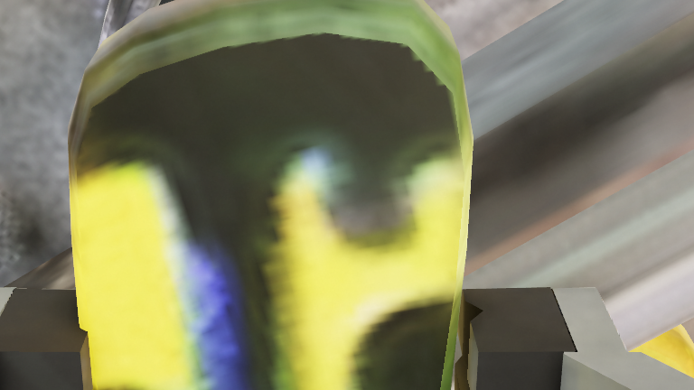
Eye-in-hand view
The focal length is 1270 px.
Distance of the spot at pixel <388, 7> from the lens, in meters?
It's 0.116m away.

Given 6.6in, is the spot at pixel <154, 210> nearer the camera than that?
Yes

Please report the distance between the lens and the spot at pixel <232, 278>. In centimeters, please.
About 12.3cm from the camera.

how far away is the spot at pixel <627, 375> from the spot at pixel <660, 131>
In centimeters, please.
Estimated: 9.2cm.

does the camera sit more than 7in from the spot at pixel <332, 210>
No

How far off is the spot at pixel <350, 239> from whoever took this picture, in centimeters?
About 12.2cm from the camera.

